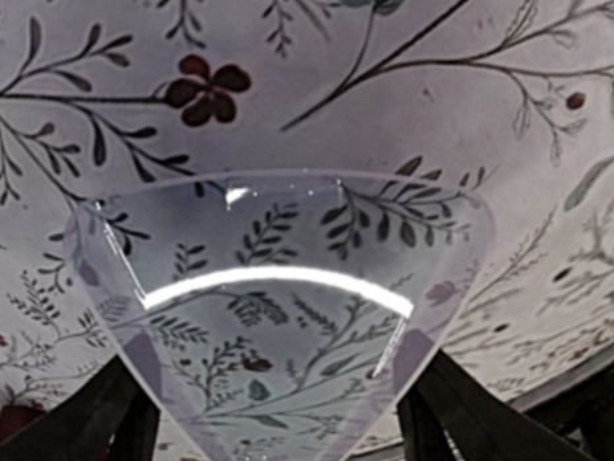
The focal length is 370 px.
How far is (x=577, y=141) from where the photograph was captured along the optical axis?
91mm

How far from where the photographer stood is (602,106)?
0.084 meters

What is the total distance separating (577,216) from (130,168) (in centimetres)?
14.9

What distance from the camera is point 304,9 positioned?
0.068 m

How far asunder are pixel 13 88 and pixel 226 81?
2.31 inches

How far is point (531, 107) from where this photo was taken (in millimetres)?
85

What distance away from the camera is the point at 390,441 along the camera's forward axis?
23.2 centimetres

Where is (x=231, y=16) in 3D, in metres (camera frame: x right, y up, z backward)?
(-0.015, 0.046, -0.068)

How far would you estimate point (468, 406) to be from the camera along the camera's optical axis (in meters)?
0.064

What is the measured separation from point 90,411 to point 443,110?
0.104 meters

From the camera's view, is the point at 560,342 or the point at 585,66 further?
the point at 560,342

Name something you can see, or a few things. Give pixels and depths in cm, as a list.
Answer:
- transparent tapered tray (228, 278): 7.9 cm

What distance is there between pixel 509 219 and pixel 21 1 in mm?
152

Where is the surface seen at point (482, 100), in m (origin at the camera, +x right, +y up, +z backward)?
(0.046, 0.033, -0.083)

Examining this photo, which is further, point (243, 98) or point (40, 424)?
point (243, 98)

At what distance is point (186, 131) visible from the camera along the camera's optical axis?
0.275ft

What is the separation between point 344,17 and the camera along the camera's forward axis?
0.070m

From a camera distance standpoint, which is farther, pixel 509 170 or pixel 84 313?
pixel 84 313
